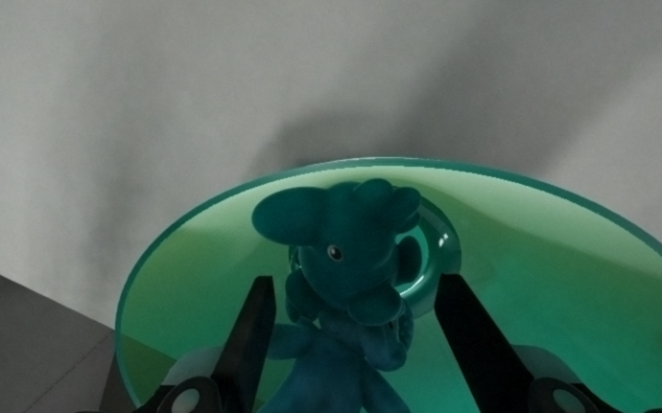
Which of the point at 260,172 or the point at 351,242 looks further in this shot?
the point at 260,172

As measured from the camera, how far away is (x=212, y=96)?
0.398ft

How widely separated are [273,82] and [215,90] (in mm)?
31

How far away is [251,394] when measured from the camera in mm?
72

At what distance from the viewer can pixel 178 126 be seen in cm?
13.0

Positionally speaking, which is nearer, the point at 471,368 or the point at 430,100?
the point at 471,368

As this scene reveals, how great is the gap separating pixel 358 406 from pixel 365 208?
9.2cm

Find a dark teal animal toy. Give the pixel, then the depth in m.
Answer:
[365,251], 0.074 m

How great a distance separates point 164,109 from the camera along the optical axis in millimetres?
128

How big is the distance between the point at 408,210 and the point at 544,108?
90 mm

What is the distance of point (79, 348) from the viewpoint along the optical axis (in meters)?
0.987

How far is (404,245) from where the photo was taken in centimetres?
10.3

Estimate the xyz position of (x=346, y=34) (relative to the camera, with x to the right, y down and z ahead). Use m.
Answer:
(0.007, -0.076, 0.102)

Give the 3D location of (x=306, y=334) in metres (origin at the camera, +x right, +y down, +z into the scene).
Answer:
(-0.011, 0.061, 0.118)

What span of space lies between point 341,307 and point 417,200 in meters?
0.064

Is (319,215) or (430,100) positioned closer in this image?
(319,215)

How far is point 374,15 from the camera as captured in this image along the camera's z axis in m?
0.098

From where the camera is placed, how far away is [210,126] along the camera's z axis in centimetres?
12.8
